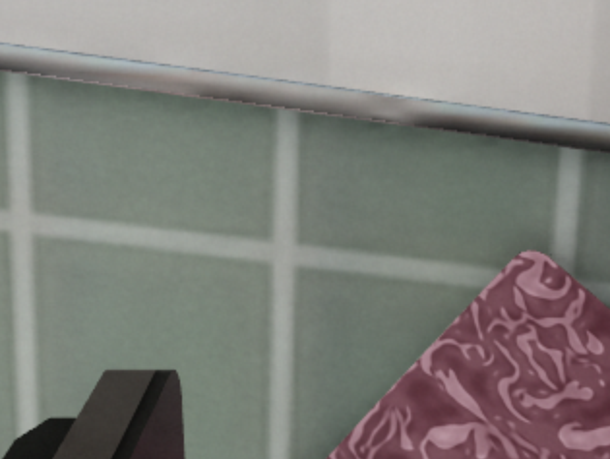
[request] Work out how far the spot at (595,119) is from the camera's viewpoint. Tell me briefly.
[reply] Maybe 18.7 centimetres.
[request] what is distance of the spot at (210,12) to the camera
Tell me briefly.
[reply] It's roughly 19.5 centimetres from the lens.
[request] Check whether the distance from the camera to the spot at (51,39) is below 10 centimetres.
[reply] nope
[request] Is distance camera to the spot at (59,35) smaller than 30 centimetres?
[reply] yep
[request] Say the depth of the spot at (244,37). Tell me briefly.
[reply] I'd say 19.5 centimetres.
